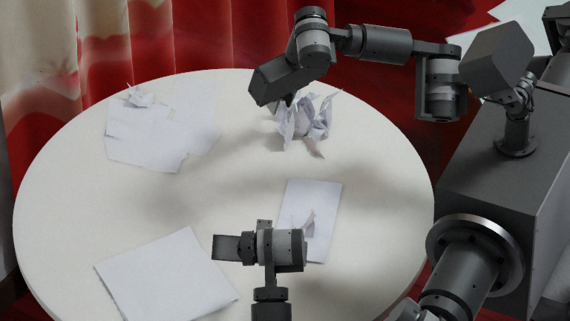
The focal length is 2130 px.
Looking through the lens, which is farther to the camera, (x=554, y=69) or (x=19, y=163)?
(x=19, y=163)

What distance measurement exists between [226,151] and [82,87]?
59.9 cm

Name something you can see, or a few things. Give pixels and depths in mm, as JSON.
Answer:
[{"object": "folded paper crane", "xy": [322, 122], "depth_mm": 4164}]

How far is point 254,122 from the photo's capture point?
421.3cm

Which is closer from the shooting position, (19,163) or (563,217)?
(563,217)

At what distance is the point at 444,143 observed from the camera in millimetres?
4887

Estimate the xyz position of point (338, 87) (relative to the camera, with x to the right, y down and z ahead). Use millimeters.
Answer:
(135, -186, 5430)

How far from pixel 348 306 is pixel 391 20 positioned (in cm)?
187.8

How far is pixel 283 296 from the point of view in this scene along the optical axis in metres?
3.47

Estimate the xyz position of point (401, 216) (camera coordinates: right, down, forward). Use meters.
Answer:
(0.219, 0.106, 4.017)

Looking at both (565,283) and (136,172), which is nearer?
(565,283)

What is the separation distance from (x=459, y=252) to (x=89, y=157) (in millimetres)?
1034

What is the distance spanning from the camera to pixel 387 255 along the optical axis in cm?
394.5

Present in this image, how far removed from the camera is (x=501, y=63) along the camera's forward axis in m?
3.32

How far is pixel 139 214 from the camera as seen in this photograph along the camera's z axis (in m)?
4.04

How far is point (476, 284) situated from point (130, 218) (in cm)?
91.6

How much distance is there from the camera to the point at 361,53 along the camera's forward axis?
3.88 metres

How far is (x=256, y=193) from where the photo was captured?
4.07 m
